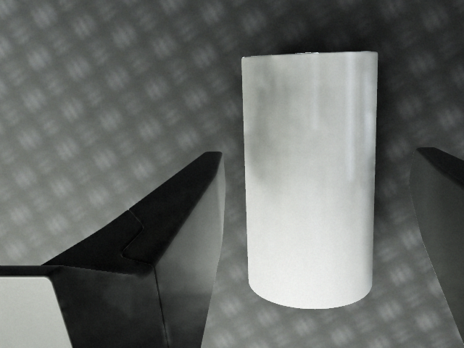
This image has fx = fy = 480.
How wide is the thick light grey cylinder at pixel <311, 194>, so I know how far to open the claw? (Unit: cm)
Answer:
3.1 centimeters
Roughly how long would you say the thick light grey cylinder at pixel <311, 194> is? (Unit: cm)
Answer:
5.8 centimeters
